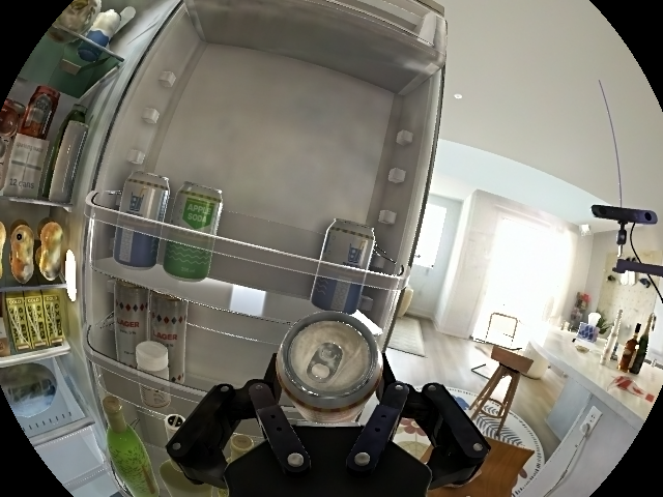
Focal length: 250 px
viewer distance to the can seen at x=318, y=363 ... 0.13 metres.
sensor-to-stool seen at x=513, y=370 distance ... 1.33 metres.
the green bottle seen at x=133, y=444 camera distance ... 0.18 metres.
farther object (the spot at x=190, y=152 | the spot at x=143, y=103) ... The spot at x=190, y=152.
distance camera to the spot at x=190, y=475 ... 0.06 metres.
